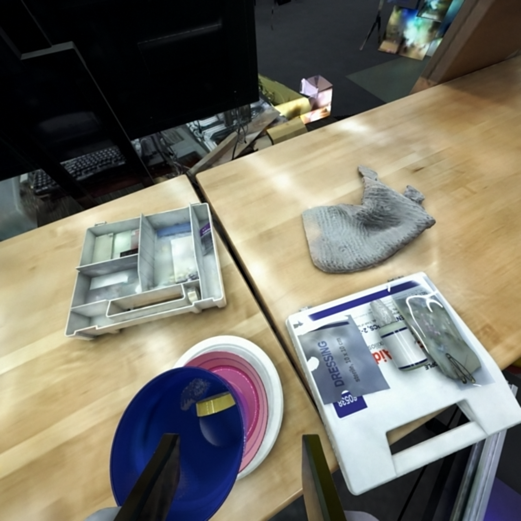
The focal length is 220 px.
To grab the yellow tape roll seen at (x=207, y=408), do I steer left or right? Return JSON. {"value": "left"}
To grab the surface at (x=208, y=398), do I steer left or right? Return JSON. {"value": "left"}
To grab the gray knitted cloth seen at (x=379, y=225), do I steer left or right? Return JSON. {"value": "right"}
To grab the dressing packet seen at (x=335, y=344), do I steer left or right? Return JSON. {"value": "right"}
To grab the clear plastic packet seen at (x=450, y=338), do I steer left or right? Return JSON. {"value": "right"}
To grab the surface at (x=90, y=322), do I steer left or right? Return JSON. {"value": "left"}
